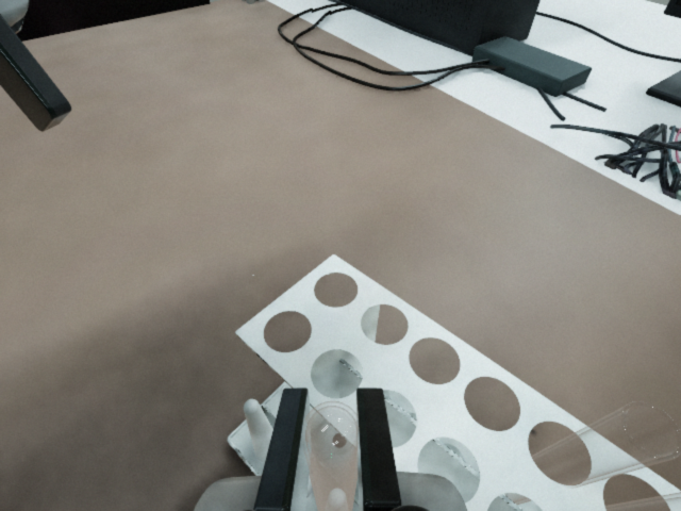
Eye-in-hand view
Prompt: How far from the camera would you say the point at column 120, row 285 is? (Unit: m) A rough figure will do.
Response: 0.33 metres from the camera.

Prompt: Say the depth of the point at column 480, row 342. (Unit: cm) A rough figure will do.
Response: Looks like 29 centimetres.

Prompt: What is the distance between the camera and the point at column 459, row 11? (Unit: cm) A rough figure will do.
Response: 64 centimetres from the camera.

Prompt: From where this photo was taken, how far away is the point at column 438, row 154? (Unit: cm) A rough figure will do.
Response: That's 46 centimetres.

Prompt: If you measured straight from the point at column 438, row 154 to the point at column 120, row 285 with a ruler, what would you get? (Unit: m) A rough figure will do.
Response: It comes to 0.36 metres.

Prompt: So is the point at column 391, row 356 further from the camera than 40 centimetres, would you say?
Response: Nope.

